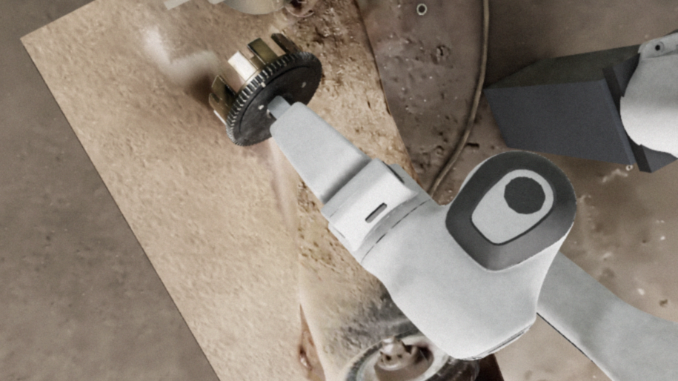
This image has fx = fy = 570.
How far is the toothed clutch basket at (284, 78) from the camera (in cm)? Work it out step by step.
Physical size ≈ 10.2 cm
Edges: (223, 122), (302, 51)
Apparent size = sqrt((302 - 223)^2 + (122 - 51)^2) = 106 px
Distance from the camera = focal length * physical size / apparent size = 570 * 10.2 / 106 = 54.8 cm
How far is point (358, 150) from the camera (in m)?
0.451
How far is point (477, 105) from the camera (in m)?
1.228
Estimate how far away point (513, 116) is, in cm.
116.0
